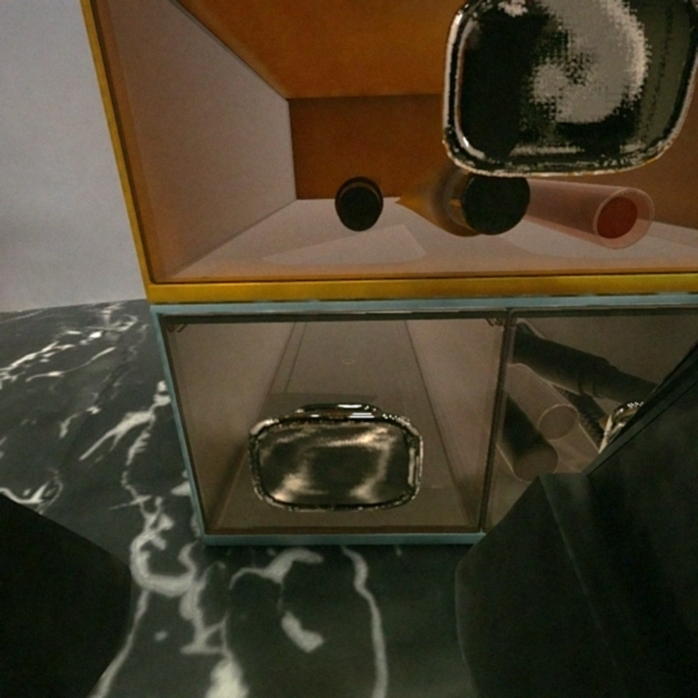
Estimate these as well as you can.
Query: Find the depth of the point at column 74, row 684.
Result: Estimated at 0.062 m.
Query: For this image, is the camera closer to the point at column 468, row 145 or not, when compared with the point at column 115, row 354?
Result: yes
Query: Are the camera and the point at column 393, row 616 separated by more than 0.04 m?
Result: yes
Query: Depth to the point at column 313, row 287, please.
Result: It's about 0.093 m away.
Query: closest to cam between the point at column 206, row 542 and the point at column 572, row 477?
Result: It's the point at column 572, row 477.
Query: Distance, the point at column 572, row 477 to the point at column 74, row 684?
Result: Looks like 0.075 m.
